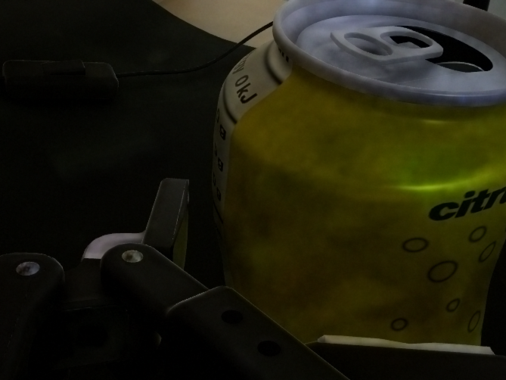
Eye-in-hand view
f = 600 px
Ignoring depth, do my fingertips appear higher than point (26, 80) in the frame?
No.
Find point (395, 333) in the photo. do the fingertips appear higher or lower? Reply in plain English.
The fingertips are higher in the photo.
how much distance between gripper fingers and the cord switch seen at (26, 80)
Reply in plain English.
Distance from the fingertips to the cord switch seen at (26, 80): 20.4 cm.
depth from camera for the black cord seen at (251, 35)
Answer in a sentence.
Along the camera's viewing axis, the black cord seen at (251, 35) is 38.5 cm out.
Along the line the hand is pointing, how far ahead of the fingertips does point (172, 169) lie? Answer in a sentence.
Looking down the gripper's axis, the fingertips are behind point (172, 169) by 11.4 cm.
